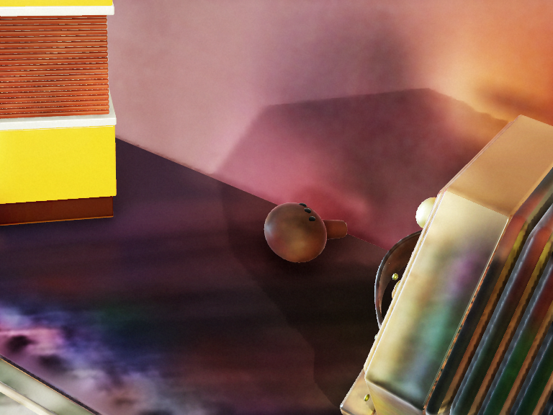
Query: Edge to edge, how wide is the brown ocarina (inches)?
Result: 1.7in
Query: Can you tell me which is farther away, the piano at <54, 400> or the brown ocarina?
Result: The brown ocarina
